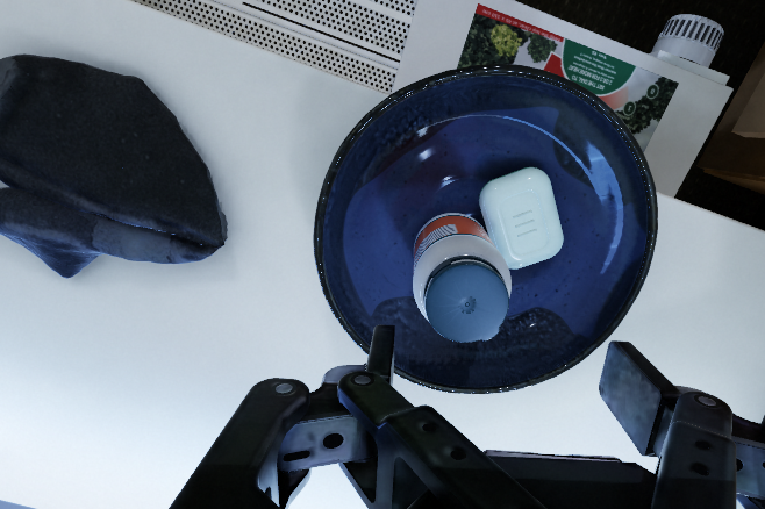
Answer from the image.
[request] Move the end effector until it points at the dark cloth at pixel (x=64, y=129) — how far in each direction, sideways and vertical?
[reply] 0.235 m to the left and 0.074 m up in the end effector's frame.
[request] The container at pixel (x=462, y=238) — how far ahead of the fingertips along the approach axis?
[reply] Roughly 0.070 m.
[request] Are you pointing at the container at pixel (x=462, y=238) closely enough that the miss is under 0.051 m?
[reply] yes
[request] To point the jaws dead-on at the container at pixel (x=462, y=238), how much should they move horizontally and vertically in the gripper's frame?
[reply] To center the container at pixel (x=462, y=238) on the tool axis, the gripper moves 0.008 m to the left and 0.024 m up.
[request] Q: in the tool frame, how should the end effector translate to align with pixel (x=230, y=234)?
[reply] 0.161 m to the left and 0.006 m up to line up with pixel (x=230, y=234).
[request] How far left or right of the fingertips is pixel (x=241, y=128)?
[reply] About 0.143 m to the left.
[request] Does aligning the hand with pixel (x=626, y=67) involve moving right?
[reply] yes
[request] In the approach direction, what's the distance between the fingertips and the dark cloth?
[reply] 0.129 m along the approach axis.
